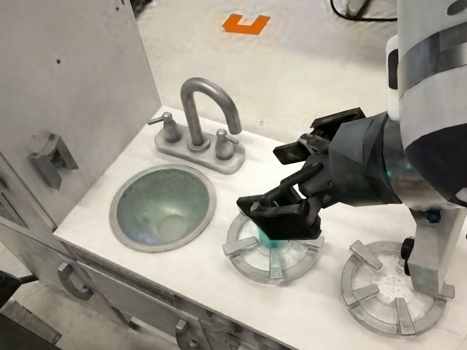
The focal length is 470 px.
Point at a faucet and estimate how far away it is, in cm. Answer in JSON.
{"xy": [221, 99], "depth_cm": 63.4}
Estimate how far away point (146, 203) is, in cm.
77.8
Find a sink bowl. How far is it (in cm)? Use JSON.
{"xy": [153, 201], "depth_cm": 78.4}
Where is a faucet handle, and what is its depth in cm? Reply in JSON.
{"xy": [225, 150], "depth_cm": 73.2}
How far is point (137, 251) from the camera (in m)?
0.676
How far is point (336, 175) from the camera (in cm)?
37.5
